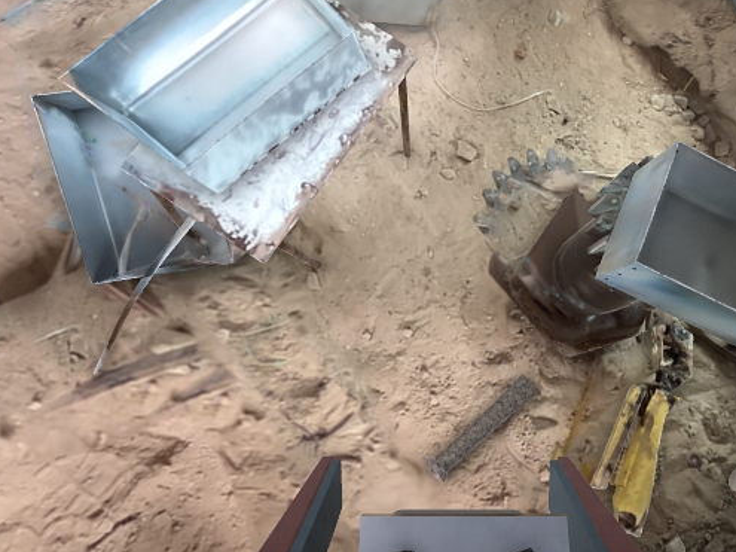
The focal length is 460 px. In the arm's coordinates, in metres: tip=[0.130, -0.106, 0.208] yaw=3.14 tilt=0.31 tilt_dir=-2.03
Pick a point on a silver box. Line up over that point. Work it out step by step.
Silver box: pixel (210, 61)
Where the gripper would land: (399, 408)
Gap right in the picture ≈ -0.150 m
Gap up in the picture ≈ 0.260 m
Picture right, in the arm's axes = (cos(yaw), sin(yaw)) = (cos(3.14), sin(3.14)) = (-1.000, 0.002)
Picture up, in the arm's axes = (-sin(yaw), cos(yaw)) = (-0.002, -1.000)
Move = gap right * picture right + gap up * picture up = -0.150 * (-1.000, 0.002) + 0.260 * (-0.002, -1.000) = (0.149, -0.260) m
New position = tip + move = (0.130, -0.106) + (0.149, -0.260) = (0.279, -0.366) m
Distance to move = sqrt(0.149^2 + (-0.260)^2) = 0.300 m
Lined up before the move (within 0.02 m)? 0.300 >= 0.02, so no
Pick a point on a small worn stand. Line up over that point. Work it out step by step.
Small worn stand: pixel (290, 182)
Where the gripper would land: (399, 408)
Gap right in the picture ≈ -0.091 m
Gap up in the picture ≈ 0.175 m
Picture right, in the arm's axes = (cos(yaw), sin(yaw)) = (cos(3.14), sin(3.14)) = (-1.000, 0.002)
Picture up, in the arm's axes = (-sin(yaw), cos(yaw)) = (-0.002, -1.000)
Move = gap right * picture right + gap up * picture up = -0.091 * (-1.000, 0.002) + 0.175 * (-0.002, -1.000) = (0.091, -0.175) m
New position = tip + move = (0.130, -0.106) + (0.091, -0.175) = (0.221, -0.281) m
Distance to move = sqrt(0.091^2 + (-0.175)^2) = 0.197 m
Lined up before the move (within 0.02 m)? 0.197 >= 0.02, so no
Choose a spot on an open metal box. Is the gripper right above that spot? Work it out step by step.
Open metal box: pixel (712, 216)
Where the gripper would land: (399, 408)
Gap right in the picture ≈ 0.221 m
Gap up in the picture ≈ 0.150 m
Picture right, in the arm's axes = (cos(yaw), sin(yaw)) = (cos(3.14), sin(3.14)) = (-1.000, 0.002)
Picture up, in the arm's axes = (-sin(yaw), cos(yaw)) = (-0.002, -1.000)
Move = gap right * picture right + gap up * picture up = 0.221 * (-1.000, 0.002) + 0.150 * (-0.002, -1.000) = (-0.221, -0.150) m
New position = tip + move = (0.130, -0.106) + (-0.221, -0.150) = (-0.091, -0.256) m
Distance to move = sqrt((-0.221)^2 + (-0.150)^2) = 0.267 m
Lined up (within 0.02 m)? 0.267 >= 0.02, so no
